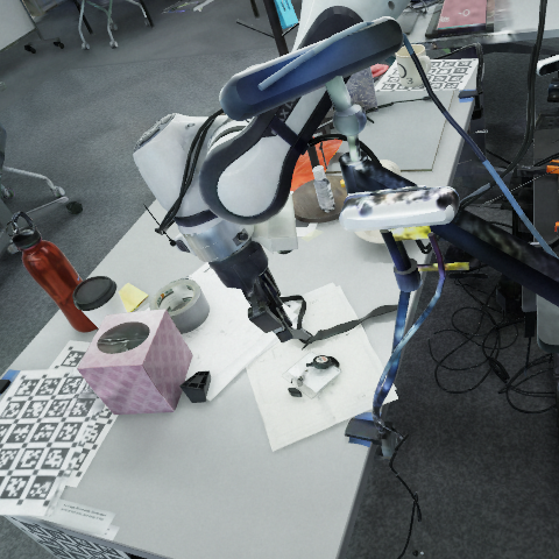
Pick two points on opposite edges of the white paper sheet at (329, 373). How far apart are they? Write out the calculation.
Physical size ≈ 20.9 cm
Edge pixels: (257, 404), (376, 354)
Size in pixels = sqrt((376 - 257)^2 + (404 - 354)^2) = 129 px
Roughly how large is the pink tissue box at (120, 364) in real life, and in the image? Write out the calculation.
Physical size ≈ 18.7 cm
Edge pixels: (77, 368), (191, 358)
Size in pixels = sqrt((191 - 77)^2 + (368 - 358)^2) = 114 px
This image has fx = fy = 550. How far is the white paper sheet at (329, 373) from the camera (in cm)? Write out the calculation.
Depth = focal length * physical size / size in pixels = 550 * 20.9 / 129 = 89.1 cm
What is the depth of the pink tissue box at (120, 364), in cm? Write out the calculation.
Depth = focal length * physical size / size in pixels = 550 * 18.7 / 114 = 90.2 cm
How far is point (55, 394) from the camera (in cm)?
99.0
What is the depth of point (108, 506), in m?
0.81
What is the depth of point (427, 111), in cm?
148.2
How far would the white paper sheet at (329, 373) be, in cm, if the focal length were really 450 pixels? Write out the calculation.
Depth = focal length * physical size / size in pixels = 450 * 20.9 / 129 = 72.9 cm
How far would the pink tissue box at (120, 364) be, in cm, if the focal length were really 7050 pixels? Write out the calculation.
Depth = focal length * physical size / size in pixels = 7050 * 18.7 / 114 = 1156.4 cm
